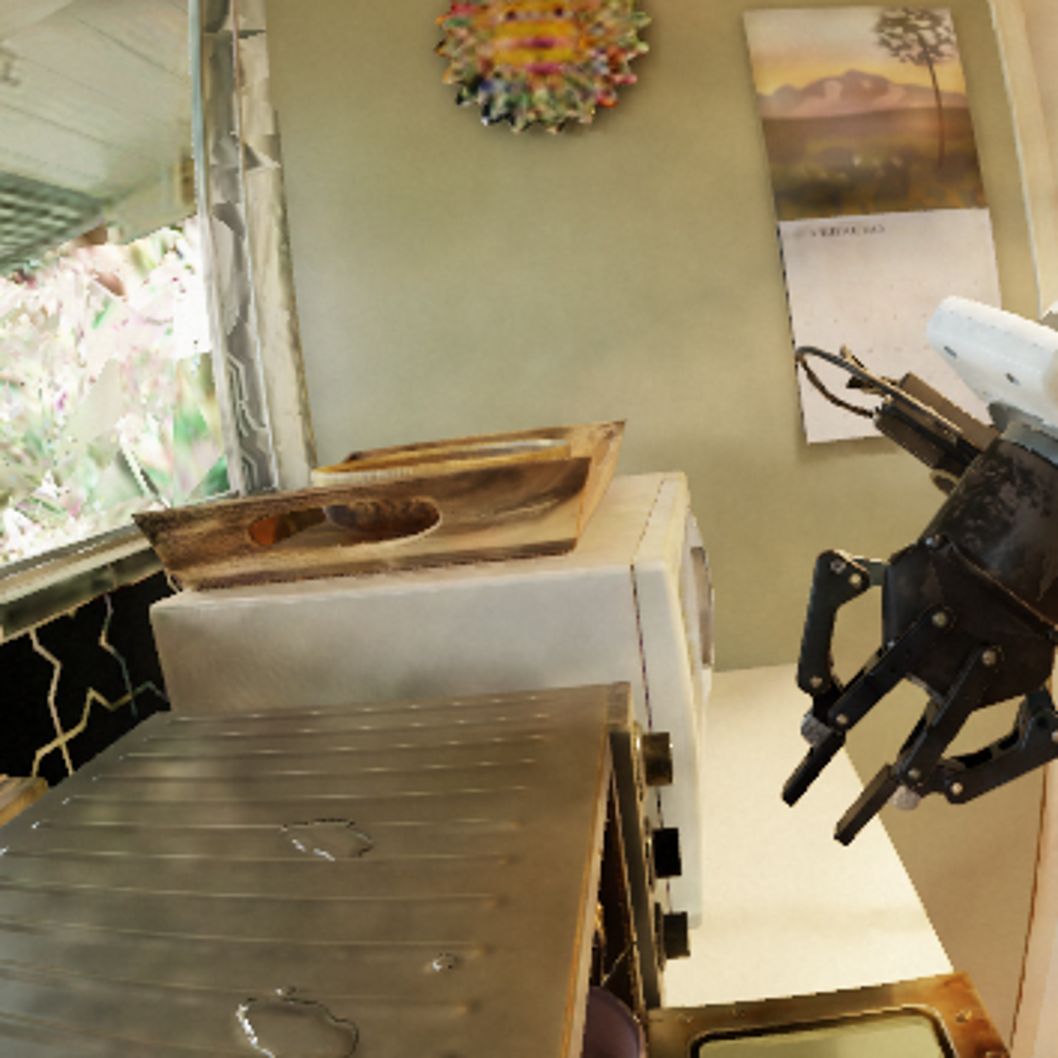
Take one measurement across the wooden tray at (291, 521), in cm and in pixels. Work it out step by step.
True size ≈ 37.0 cm
Edge pixels: (144, 532), (609, 485)
Size in pixels = √((609 − 144)² + (532 − 485)²) = 467 px
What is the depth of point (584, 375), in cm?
117.1
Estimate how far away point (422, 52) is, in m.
1.097
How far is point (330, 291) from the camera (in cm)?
116.7
